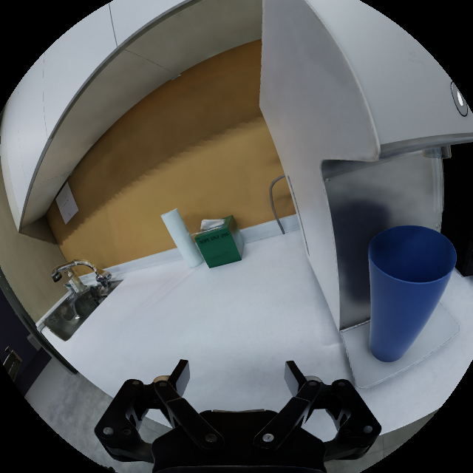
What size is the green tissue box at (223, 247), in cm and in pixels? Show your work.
Actual size ≈ 12.5 cm
Edge pixels: (213, 227), (231, 262)
Size in pixels = √((231 − 213)² + (262 − 227)²) = 39 px
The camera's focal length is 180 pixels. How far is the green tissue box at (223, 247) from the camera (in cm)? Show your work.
Depth = focal length × actual size / size in pixels = 180 × 12.5 / 39 = 57.7 cm
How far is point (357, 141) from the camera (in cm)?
6.3
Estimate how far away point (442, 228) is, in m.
0.201
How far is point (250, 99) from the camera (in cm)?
47.4
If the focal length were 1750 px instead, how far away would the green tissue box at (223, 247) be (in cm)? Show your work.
Depth = focal length × actual size / size in pixels = 1750 × 12.5 / 39 = 560.9 cm
